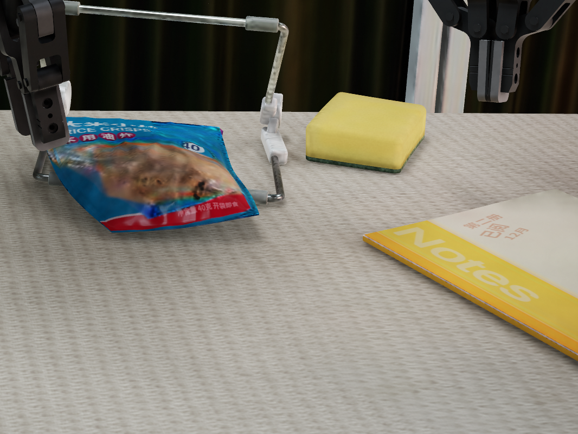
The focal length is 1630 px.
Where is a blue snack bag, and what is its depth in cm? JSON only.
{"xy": [143, 156], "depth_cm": 101.8}
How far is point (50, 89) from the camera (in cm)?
95.6
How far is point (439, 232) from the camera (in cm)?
99.0
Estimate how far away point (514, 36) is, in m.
0.988
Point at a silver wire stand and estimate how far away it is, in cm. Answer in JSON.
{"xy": [273, 150], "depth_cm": 112.9}
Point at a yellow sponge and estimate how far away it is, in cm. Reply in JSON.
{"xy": [369, 136], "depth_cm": 112.8}
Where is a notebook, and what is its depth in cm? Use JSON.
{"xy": [536, 239], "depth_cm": 97.7}
